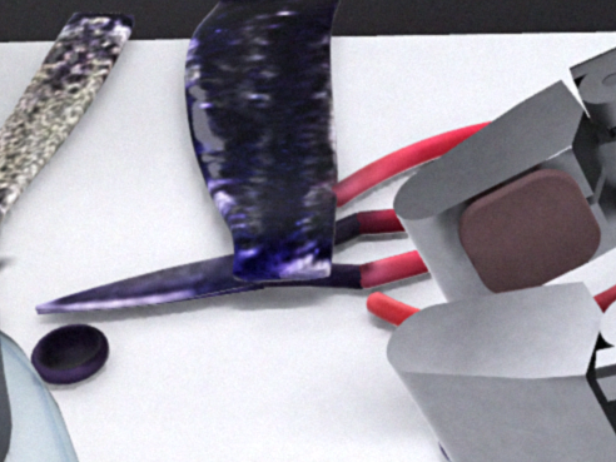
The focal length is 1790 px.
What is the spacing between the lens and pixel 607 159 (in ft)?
1.431

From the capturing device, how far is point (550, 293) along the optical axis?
1.260 ft

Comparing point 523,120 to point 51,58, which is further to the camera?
point 51,58

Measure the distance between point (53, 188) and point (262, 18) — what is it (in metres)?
0.103

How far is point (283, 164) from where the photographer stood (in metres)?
0.560

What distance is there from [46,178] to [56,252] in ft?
0.134

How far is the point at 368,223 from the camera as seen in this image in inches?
20.89

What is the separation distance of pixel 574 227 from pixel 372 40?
0.674 feet

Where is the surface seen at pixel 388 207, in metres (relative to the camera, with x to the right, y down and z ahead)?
(0.025, -0.007, 0.545)

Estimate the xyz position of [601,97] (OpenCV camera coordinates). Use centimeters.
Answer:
(7.0, -3.2, 42.8)

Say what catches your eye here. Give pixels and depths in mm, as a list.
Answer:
- red handled scissors (213,269): 525 mm
- speckled strip (75,45): 640 mm
- dark curved strip (289,213): 530 mm
- dark button (61,351): 512 mm

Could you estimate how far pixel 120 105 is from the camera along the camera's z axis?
61.5 centimetres

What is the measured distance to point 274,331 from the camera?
0.509 m

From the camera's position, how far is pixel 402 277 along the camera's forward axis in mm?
513

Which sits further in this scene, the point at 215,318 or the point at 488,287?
the point at 215,318

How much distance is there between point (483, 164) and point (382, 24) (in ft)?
5.423

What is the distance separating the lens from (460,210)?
0.426 metres

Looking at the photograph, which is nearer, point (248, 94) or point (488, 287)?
point (488, 287)
